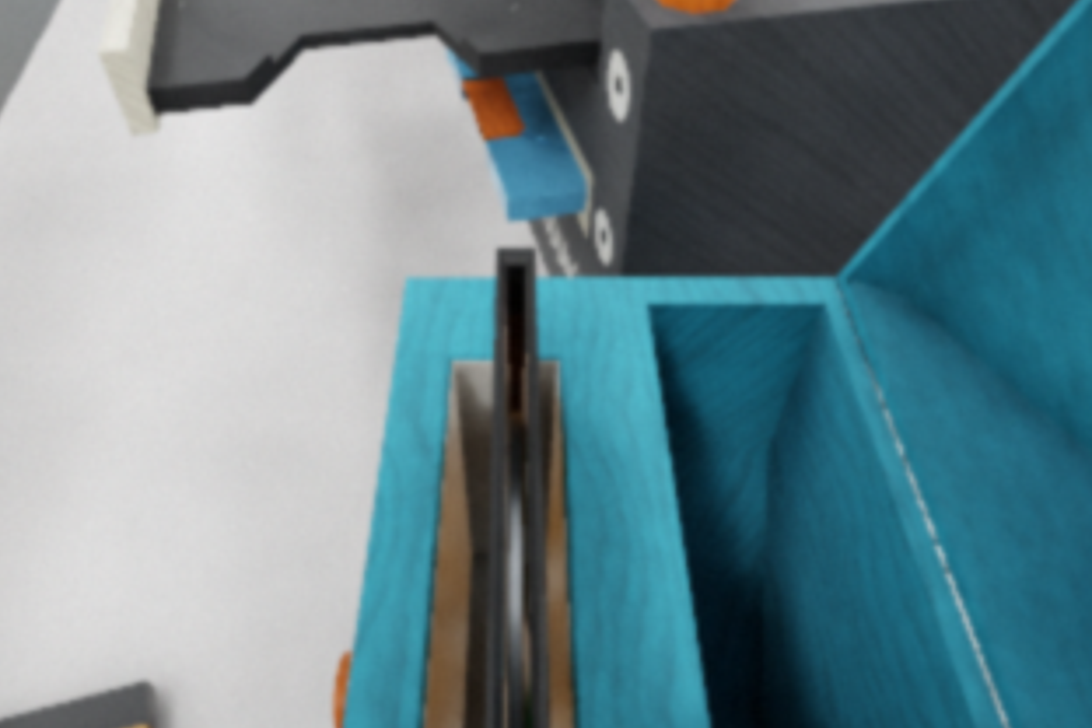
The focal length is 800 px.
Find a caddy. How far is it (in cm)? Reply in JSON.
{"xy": [540, 166], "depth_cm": 30.6}
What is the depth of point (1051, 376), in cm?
18.9
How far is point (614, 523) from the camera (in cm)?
15.8
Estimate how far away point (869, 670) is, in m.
0.17
